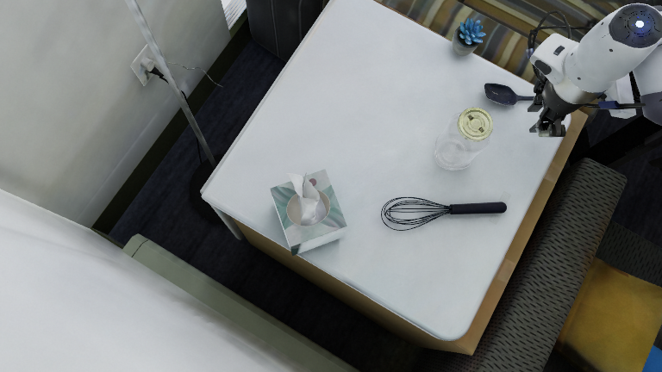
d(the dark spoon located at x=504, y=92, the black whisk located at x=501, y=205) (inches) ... 10.6
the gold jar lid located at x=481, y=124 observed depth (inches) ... 37.9
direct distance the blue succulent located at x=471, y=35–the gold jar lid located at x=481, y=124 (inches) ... 10.3
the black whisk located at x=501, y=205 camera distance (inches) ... 42.4
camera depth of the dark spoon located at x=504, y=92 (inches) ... 46.0
